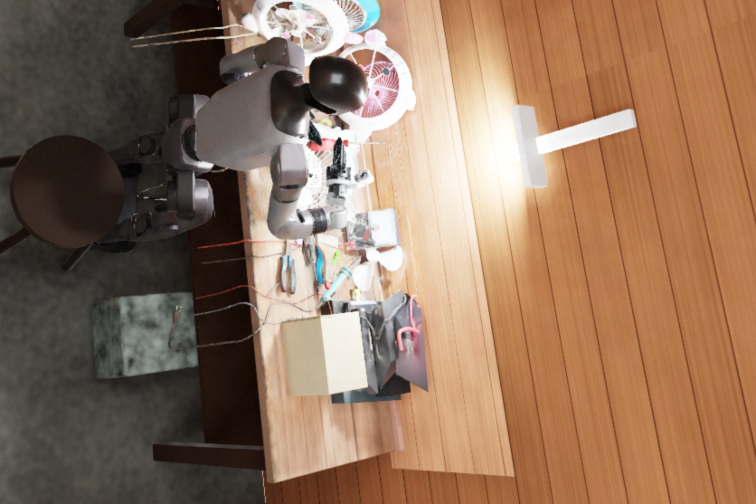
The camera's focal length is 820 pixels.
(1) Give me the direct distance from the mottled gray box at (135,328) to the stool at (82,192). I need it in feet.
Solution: 1.6 ft
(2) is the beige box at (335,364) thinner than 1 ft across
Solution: yep
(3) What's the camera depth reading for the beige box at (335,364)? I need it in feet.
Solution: 6.7 ft
